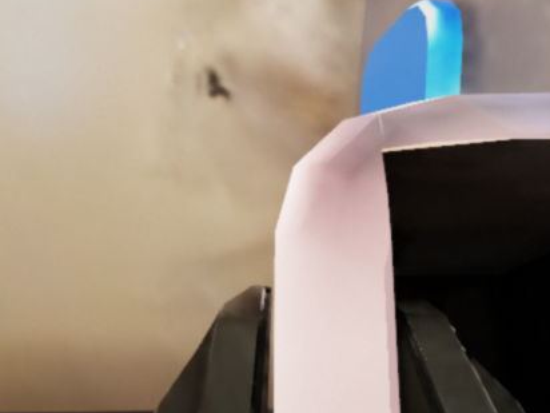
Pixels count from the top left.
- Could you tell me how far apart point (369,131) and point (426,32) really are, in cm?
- 18.8 cm
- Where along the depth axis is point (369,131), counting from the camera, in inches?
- 3.6 in
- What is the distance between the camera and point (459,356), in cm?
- 6.6 cm
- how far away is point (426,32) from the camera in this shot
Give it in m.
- 0.253 m
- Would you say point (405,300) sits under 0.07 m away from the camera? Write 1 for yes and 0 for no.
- 0
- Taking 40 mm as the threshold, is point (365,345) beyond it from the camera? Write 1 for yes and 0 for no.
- 1
